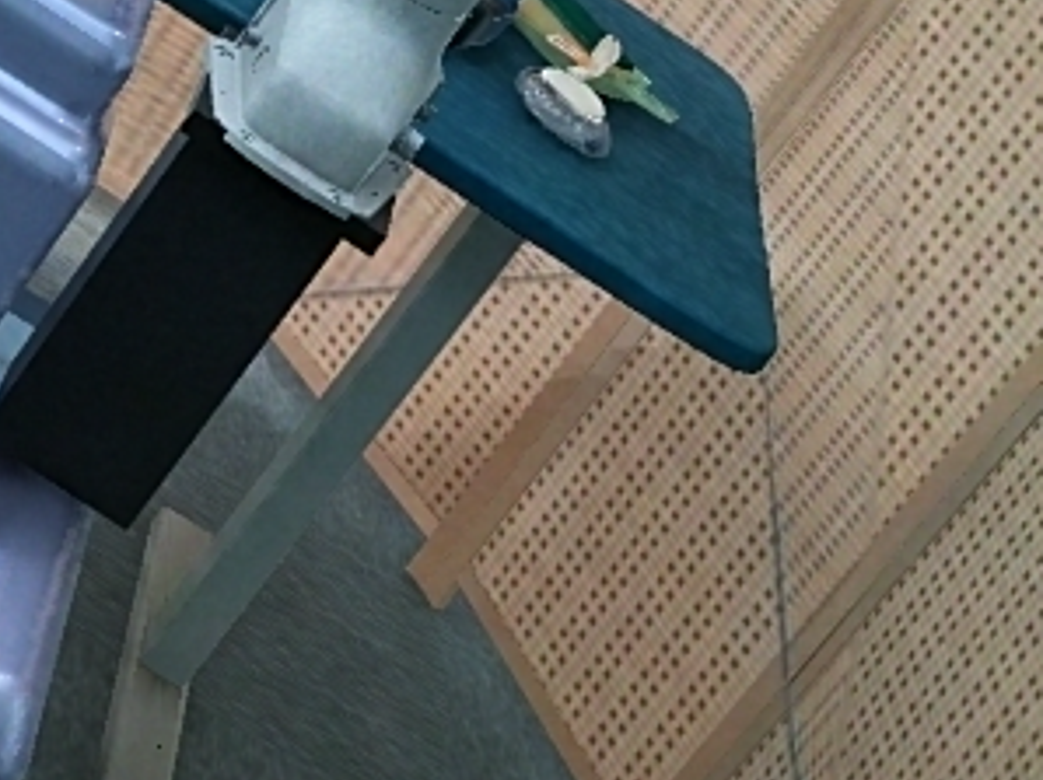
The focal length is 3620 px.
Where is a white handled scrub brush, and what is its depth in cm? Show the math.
Pixel: (582, 131)
Edges: (518, 89), (597, 95)
Size in pixels = √((597 - 518)² + (95 - 89)²) = 79 px
Actual size ≈ 7.0 cm
Distance = focal length · actual size / size in pixels = 3620 · 7.0 / 79 = 320.8 cm
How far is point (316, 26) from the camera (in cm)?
267.0
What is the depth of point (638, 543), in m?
3.84
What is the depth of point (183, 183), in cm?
273.2
